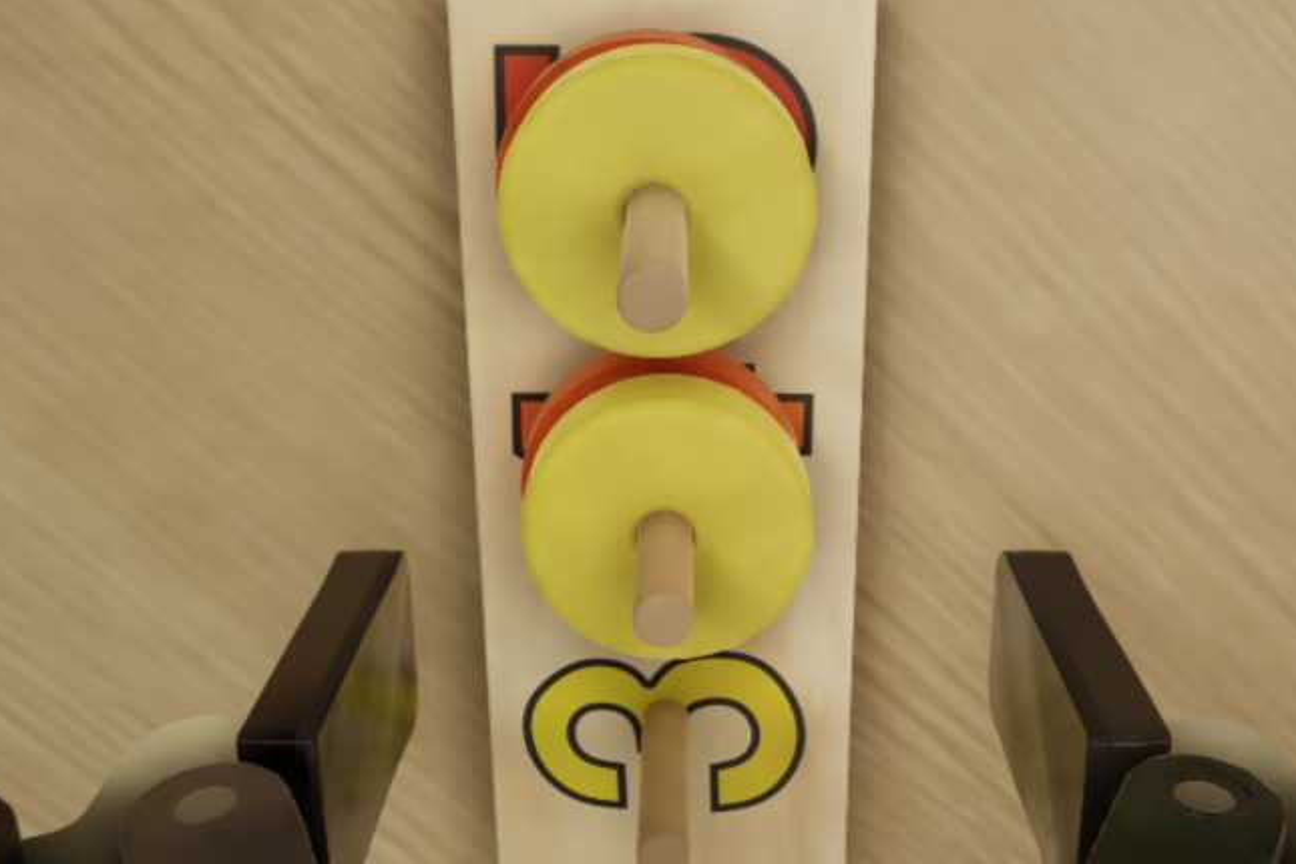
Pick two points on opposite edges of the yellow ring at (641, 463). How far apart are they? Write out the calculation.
Physical size ≈ 3.6 cm
Edge pixels: (520, 516), (813, 516)
Apparent size = 813 - 520 = 293 px
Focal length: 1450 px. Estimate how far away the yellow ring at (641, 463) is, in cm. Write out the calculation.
Depth = focal length · physical size / apparent size = 1450 · 3.6 / 293 = 17.8 cm
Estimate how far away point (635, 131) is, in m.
0.163
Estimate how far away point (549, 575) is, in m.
0.182
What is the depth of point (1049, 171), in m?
0.200
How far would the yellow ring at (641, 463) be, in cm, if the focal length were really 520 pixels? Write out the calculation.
Depth = focal length · physical size / apparent size = 520 · 3.6 / 293 = 6.4 cm
